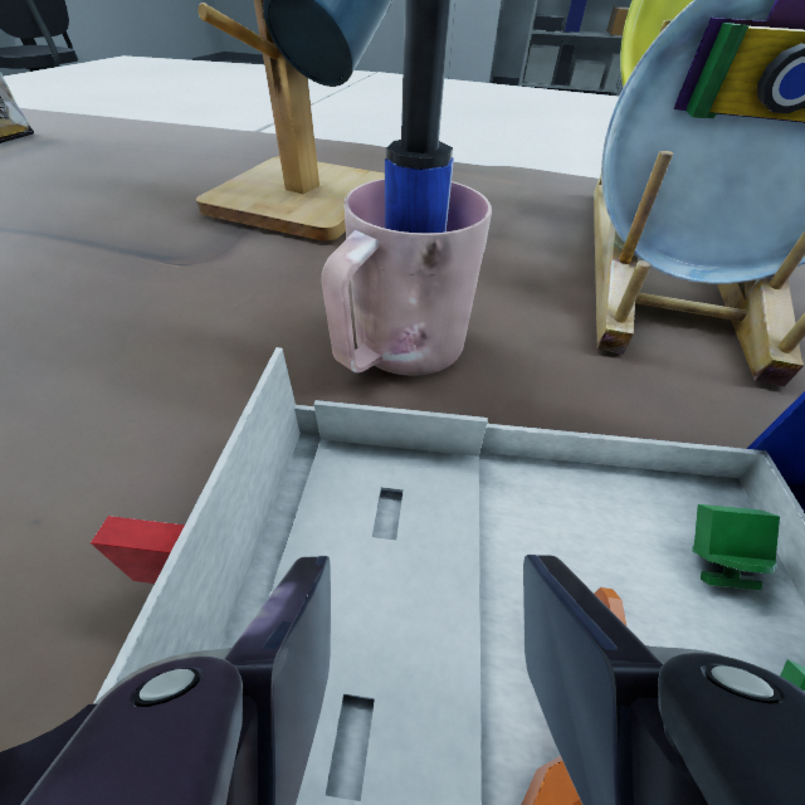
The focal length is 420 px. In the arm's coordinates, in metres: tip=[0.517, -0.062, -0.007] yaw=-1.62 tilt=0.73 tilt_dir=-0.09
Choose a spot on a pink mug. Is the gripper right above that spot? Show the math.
Pink mug: pixel (419, 297)
Spot straight below the gripper: (406, 695)
Offset right in the image ≈ 0.006 m
Offset up in the image ≈ 0.174 m
Image right, in the arm's axes = (cos(yaw), sin(yaw)) = (cos(-1.62), sin(-1.62)) = (-0.049, -0.999)
Image up, in the arm's axes = (-sin(yaw), cos(yaw)) = (0.999, -0.049)
Move = offset right × image right + offset up × image up = 0.006 × (-0.049, -0.999) + 0.174 × (0.999, -0.049) = (0.174, -0.015) m
Goal = tip + move = (0.517, -0.062) + (0.174, -0.015) = (0.691, -0.077) m
Length of the move = √(0.174² + (-0.015)²) = 0.175 m
Lined up (within 0.02 m)? 0.175 ≥ 0.02, so no
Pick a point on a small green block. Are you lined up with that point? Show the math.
Small green block: pixel (730, 535)
Spot straight below the gripper: (406, 695)
Offset right in the image ≈ 0.134 m
Offset up in the image ≈ 0.053 m
Image right, in the arm's axes = (cos(yaw), sin(yaw)) = (cos(-1.62), sin(-1.62)) = (-0.049, -0.999)
Image up, in the arm's axes = (-sin(yaw), cos(yaw)) = (0.999, -0.049)
Move = offset right × image right + offset up × image up = 0.134 × (-0.049, -0.999) + 0.053 × (0.999, -0.049) = (0.046, -0.136) m
Goal = tip + move = (0.517, -0.062) + (0.046, -0.136) = (0.563, -0.198) m
Length of the move = √(0.046² + (-0.136)²) = 0.144 m
Lined up (within 0.02 m)? 0.144 ≥ 0.02, so no
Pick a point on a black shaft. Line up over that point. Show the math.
Black shaft: pixel (416, 24)
Spot straight below the gripper: (406, 695)
Offset right in the image ≈ 0.000 m
Offset up in the image ≈ 0.205 m
Image right, in the arm's axes = (cos(yaw), sin(yaw)) = (cos(-1.62), sin(-1.62)) = (-0.049, -0.999)
Image up, in the arm's axes = (-sin(yaw), cos(yaw)) = (0.999, -0.049)
Move = offset right × image right + offset up × image up = 0.000 × (-0.049, -0.999) + 0.205 × (0.999, -0.049) = (0.205, -0.010) m
Goal = tip + move = (0.517, -0.062) + (0.205, -0.010) = (0.722, -0.072) m
Length of the move = √(0.205² + (-0.010)²) = 0.205 m
Lined up already (within 0.02 m)? 0.205 ≥ 0.02, so no
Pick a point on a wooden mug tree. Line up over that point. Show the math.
Wooden mug tree: pixel (291, 205)
Spot straight below the gripper: (406, 695)
Offset right in the image ≈ -0.113 m
Offset up in the image ≈ 0.411 m
Image right, in the arm's axes = (cos(yaw), sin(yaw)) = (cos(-1.62), sin(-1.62)) = (-0.049, -0.999)
Image up, in the arm's axes = (-sin(yaw), cos(yaw)) = (0.999, -0.049)
Move = offset right × image right + offset up × image up = -0.113 × (-0.049, -0.999) + 0.411 × (0.999, -0.049) = (0.416, 0.093) m
Goal = tip + move = (0.517, -0.062) + (0.416, 0.093) = (0.933, 0.031) m
Length of the move = √(0.416² + 0.093²) = 0.426 m
Lined up already (within 0.02 m)? 0.426 ≥ 0.02, so no
